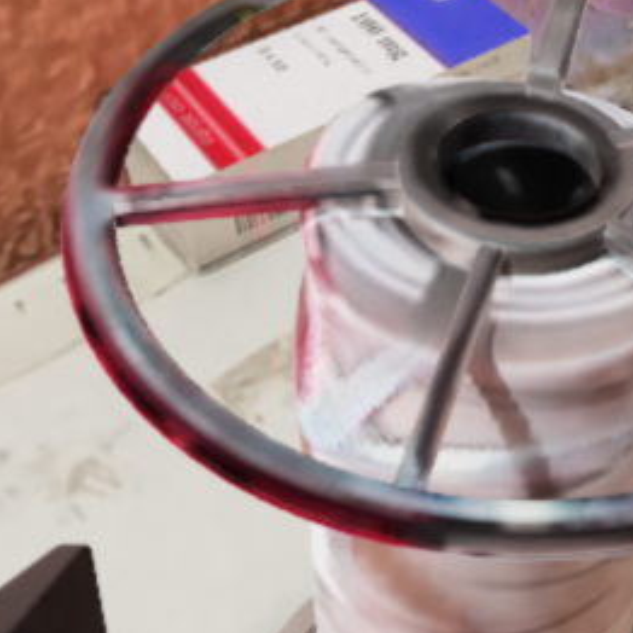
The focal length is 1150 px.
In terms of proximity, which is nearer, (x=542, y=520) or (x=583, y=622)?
(x=542, y=520)

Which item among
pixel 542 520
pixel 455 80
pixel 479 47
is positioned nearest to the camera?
pixel 542 520

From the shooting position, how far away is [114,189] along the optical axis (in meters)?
0.117

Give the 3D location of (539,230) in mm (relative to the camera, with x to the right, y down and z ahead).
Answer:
(21, -8, 107)

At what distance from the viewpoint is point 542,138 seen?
12.3 centimetres

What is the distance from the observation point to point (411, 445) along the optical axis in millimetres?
93

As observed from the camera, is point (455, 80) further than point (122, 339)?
Yes

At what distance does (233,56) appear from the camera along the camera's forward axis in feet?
1.056

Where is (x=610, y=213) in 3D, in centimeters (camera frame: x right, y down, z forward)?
(2.8, -1.0, 10.8)

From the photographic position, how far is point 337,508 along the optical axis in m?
0.090

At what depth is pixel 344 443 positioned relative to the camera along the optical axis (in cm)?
12.4

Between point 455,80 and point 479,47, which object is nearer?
point 455,80

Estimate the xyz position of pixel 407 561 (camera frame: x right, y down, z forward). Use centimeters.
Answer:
(1.0, 2.8, 13.2)

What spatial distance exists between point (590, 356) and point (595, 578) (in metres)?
0.041

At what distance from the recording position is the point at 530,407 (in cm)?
10.9

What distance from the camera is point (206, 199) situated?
0.378ft

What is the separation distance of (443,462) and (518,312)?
0.062ft

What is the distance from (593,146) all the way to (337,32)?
0.220 metres

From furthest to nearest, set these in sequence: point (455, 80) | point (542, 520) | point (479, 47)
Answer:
1. point (479, 47)
2. point (455, 80)
3. point (542, 520)

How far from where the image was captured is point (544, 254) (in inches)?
4.23

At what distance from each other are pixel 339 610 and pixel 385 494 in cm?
7.0
